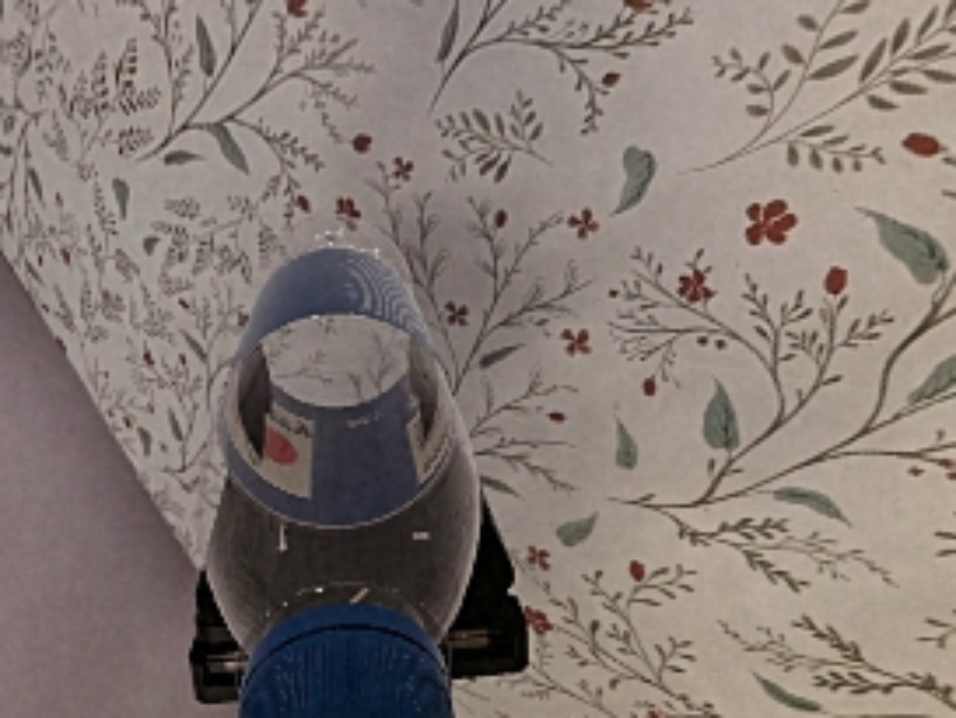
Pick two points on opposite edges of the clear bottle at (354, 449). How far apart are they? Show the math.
Real size ≈ 5.4 cm
Endpoints: (200, 468), (468, 436)
Apparent size = √((468 - 200)² + (468 - 436)²) = 270 px
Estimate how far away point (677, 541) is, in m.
0.317
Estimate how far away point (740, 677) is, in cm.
32.3
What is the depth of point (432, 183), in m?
0.327
